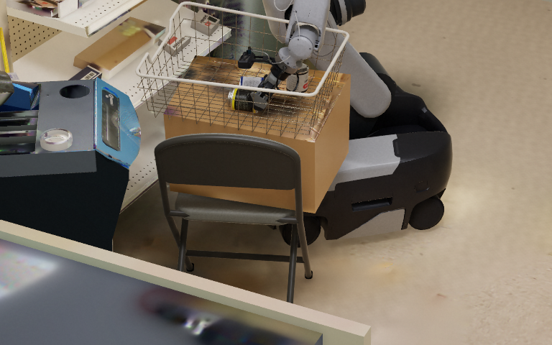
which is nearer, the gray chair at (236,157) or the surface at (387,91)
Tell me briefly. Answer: Going with the gray chair at (236,157).
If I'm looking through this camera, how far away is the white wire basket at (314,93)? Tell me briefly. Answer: Maybe 3.92 m.
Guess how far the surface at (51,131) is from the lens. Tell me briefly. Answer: Looks like 3.85 m.
